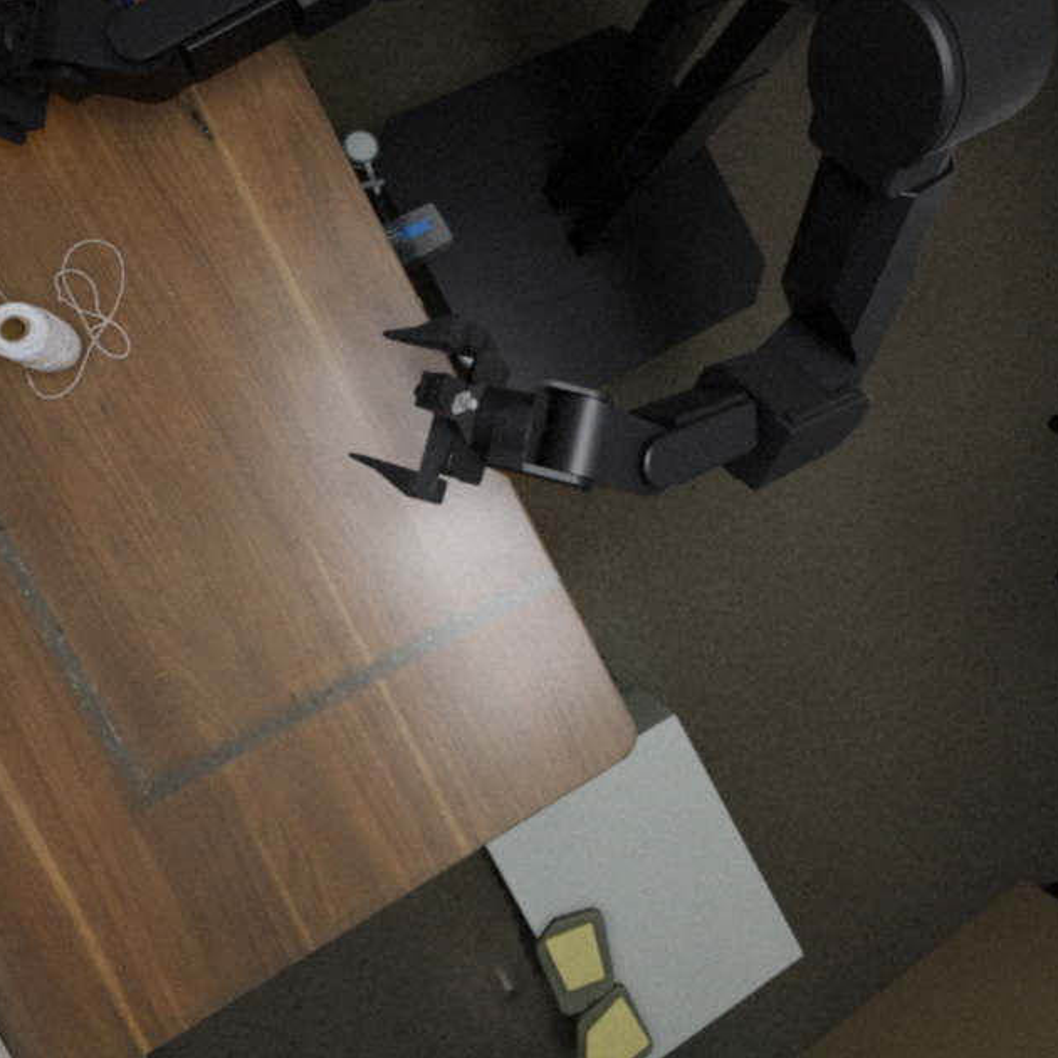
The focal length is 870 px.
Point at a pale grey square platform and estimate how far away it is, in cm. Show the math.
Position in the image: (662, 954)
Opposite edges: (535, 936), (737, 828)
Size in pixels = sqrt((737 - 535)^2 + (936 - 828)^2) = 229 px
Actual size: about 41.0 cm
Depth = focal length * actual size / size in pixels = 870 * 41.0 / 229 = 155.8 cm
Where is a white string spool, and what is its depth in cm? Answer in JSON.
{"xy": [31, 333], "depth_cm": 77.1}
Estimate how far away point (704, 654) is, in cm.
191.0
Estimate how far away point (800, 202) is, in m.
2.044
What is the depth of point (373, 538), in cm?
92.4
